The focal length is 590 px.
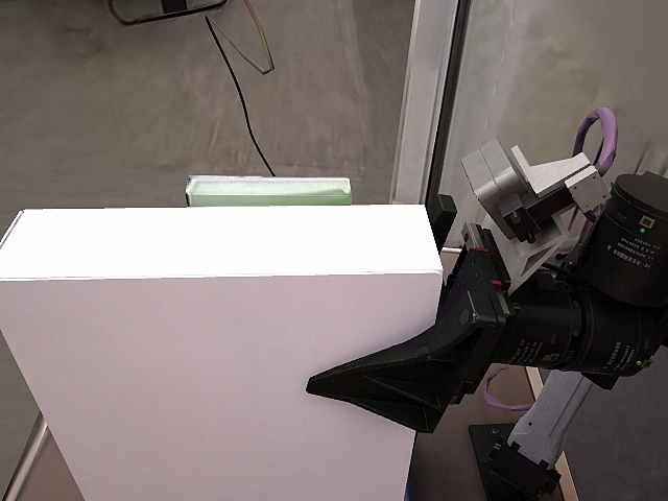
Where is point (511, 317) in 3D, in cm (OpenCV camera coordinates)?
(9.4, 3.6, 31.1)

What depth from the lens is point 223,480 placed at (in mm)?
422

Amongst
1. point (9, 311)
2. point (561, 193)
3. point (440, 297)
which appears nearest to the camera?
point (561, 193)

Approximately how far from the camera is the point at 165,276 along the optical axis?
0.987 ft

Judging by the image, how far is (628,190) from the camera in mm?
329

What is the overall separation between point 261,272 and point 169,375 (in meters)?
0.096

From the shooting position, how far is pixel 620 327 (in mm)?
356

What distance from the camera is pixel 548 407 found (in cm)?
71.6

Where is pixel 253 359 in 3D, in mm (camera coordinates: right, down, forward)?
(-47, 63, 341)

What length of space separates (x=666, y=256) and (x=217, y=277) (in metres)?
0.242

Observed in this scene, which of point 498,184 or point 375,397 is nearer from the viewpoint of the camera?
point 498,184

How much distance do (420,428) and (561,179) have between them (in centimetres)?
16.7

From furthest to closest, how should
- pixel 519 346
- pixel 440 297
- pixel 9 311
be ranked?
pixel 440 297 > pixel 519 346 > pixel 9 311

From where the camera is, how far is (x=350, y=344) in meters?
0.337

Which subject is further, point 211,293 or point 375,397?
point 375,397

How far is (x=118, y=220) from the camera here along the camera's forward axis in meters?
0.336

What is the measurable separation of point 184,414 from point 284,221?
0.463ft

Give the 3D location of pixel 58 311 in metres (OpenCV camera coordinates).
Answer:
(-0.145, 0.032, 0.310)

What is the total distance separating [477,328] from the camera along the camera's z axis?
11.99 inches

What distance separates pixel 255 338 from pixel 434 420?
0.116m

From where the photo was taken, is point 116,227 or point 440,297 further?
point 440,297

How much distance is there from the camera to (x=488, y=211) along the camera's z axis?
0.307 meters

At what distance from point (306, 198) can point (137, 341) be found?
0.553m
